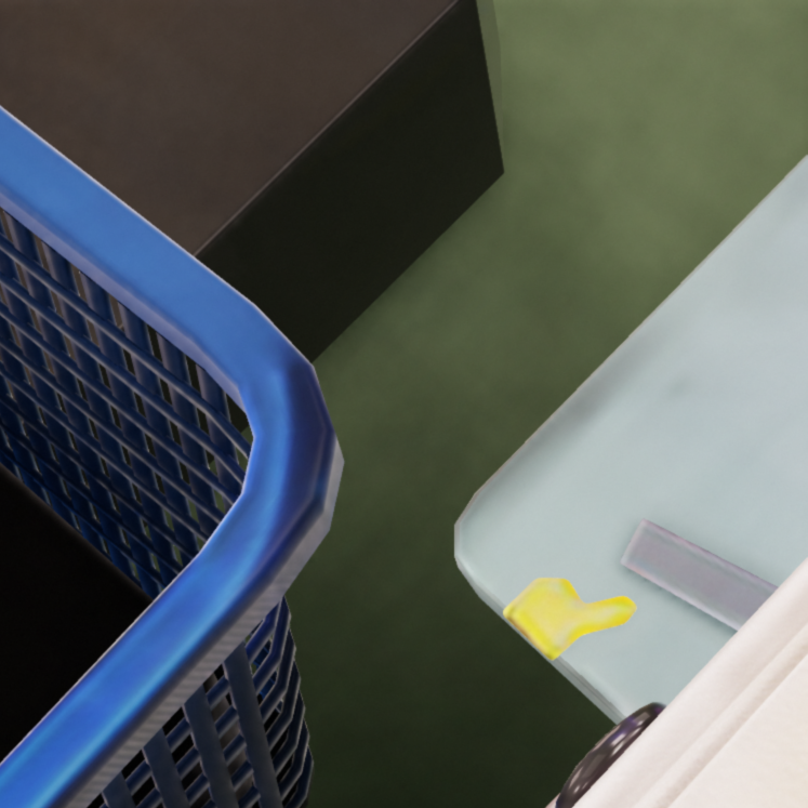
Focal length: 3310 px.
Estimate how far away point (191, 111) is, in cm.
175.2
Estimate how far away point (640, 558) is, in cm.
106.8
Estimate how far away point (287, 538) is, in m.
1.106
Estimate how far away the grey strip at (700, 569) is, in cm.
114.3
